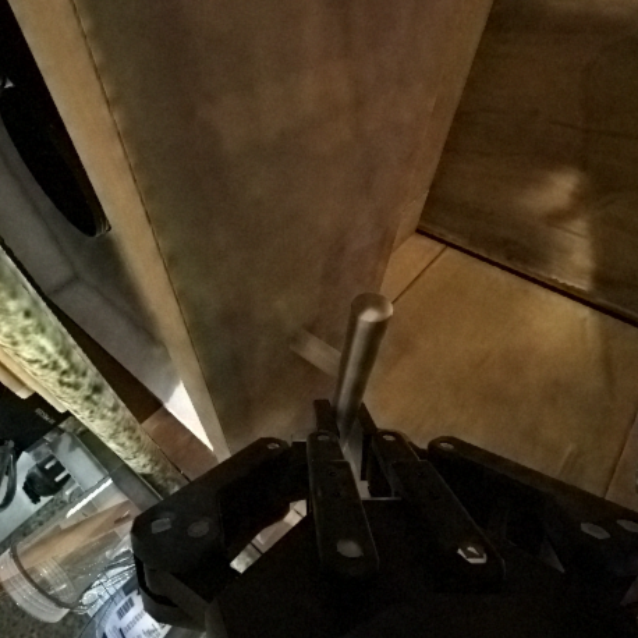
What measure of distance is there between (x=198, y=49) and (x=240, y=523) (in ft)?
0.36

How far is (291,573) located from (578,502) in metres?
0.08

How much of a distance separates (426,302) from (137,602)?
667 millimetres

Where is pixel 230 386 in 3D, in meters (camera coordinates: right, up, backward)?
(-0.032, -0.024, -0.115)

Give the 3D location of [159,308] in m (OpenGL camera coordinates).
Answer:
(-0.042, 0.001, -0.087)

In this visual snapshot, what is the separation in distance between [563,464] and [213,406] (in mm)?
595

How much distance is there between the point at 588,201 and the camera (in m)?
0.77

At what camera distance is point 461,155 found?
853 mm

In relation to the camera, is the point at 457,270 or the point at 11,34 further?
the point at 457,270

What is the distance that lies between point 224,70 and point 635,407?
2.505ft

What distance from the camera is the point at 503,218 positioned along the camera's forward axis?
87.0cm

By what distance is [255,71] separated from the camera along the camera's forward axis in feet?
0.23

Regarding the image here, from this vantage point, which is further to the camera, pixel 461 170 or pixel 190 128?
pixel 461 170

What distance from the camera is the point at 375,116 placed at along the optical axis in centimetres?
11.2

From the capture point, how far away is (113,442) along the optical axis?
0.31 meters

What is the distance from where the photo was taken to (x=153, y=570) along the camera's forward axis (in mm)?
72

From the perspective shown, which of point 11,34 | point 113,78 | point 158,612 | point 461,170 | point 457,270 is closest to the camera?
point 113,78

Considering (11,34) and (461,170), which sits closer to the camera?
(11,34)

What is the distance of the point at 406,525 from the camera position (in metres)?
0.09

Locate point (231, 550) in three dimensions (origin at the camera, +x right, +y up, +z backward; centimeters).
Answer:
(-2.8, -7.2, -9.6)

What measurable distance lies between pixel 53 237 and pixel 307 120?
52.8cm

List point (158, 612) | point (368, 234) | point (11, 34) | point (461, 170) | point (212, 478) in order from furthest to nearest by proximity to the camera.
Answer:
point (461, 170), point (11, 34), point (368, 234), point (212, 478), point (158, 612)

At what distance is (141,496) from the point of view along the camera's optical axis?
36.8cm
